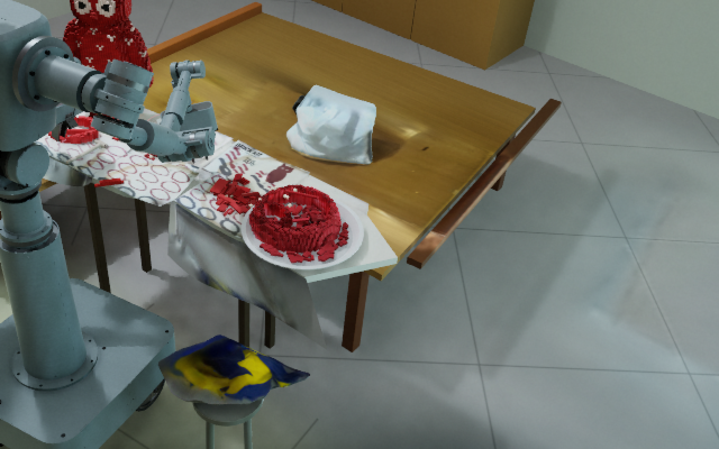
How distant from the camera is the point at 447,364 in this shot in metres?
2.99

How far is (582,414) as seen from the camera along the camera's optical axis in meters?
2.85

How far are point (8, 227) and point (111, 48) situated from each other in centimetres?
75.8

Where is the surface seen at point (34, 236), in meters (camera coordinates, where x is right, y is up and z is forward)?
(-0.850, -0.031, 2.010)

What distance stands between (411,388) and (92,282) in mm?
1376

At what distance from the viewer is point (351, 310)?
286.9cm

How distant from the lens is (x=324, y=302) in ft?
10.47

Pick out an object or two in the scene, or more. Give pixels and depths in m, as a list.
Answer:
- red brick structure [278,196]: 2.357 m
- white printed sheet [96,164]: 2.464 m
- white plastic bag [331,125]: 3.150 m
- white instruction sheet [269,167]: 2.539 m

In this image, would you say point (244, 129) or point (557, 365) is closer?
point (557, 365)

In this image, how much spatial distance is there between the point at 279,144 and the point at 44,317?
1.37 m

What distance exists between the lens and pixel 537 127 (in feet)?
11.71

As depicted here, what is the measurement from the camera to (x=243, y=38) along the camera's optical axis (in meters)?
4.01

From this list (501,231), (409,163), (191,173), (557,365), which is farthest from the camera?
(501,231)

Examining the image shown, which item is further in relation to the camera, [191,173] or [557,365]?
[557,365]

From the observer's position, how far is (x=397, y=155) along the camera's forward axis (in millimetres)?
3275

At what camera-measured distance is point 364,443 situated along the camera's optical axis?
2665 mm

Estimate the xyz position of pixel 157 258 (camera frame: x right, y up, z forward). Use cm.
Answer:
(-86.8, -14.7, 330.8)

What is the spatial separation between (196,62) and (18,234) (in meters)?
0.68
